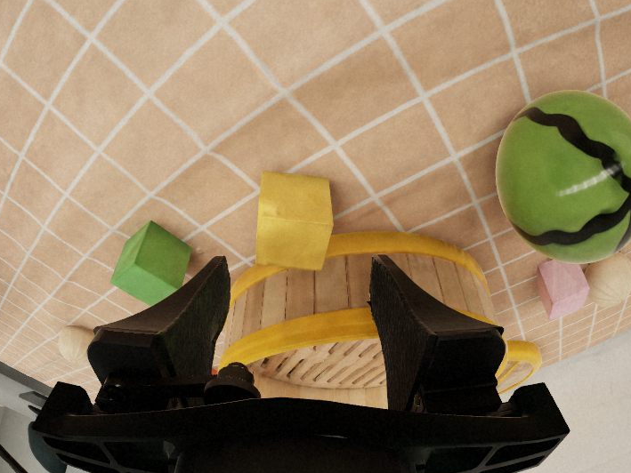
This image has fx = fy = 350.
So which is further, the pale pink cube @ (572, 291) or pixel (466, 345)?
The pale pink cube @ (572, 291), by depth.

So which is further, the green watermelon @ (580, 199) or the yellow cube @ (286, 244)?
The yellow cube, by depth.

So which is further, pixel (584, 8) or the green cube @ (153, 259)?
The green cube @ (153, 259), by depth.

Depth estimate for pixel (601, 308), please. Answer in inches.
It's roughly 12.2 in from the lens.

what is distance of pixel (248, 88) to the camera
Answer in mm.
It's roughly 137 mm from the lens.

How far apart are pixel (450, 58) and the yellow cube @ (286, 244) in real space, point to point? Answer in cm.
My estimate is 11.2 cm.

